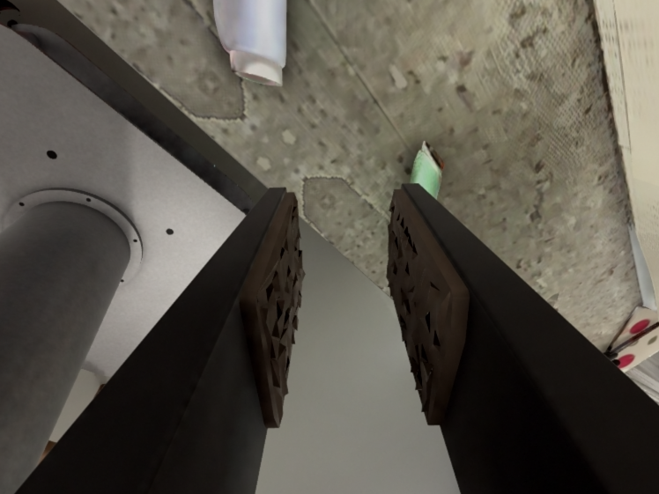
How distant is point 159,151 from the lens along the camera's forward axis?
0.541 metres

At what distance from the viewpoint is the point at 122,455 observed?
0.066 ft

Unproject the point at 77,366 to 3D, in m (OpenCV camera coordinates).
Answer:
(-0.282, 0.139, 0.361)

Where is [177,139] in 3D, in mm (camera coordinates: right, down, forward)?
(-291, -195, 665)

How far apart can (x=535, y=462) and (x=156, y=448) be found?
0.028m

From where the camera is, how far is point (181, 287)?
65.5cm

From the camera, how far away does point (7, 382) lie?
26.9 cm

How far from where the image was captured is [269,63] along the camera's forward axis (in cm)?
11.8

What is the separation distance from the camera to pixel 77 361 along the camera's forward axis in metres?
0.360

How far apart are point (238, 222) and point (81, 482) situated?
62.7 cm

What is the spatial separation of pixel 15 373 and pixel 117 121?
14.64 inches

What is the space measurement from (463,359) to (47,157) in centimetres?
65.0

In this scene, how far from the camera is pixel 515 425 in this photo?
0.027 metres

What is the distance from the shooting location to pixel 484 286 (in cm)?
3.7

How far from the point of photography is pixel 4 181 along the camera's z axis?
1.662ft

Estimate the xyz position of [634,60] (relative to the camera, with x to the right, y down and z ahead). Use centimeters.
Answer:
(12.3, -7.3, 14.0)

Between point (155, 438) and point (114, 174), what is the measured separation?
623mm

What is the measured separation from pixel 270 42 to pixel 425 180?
78mm
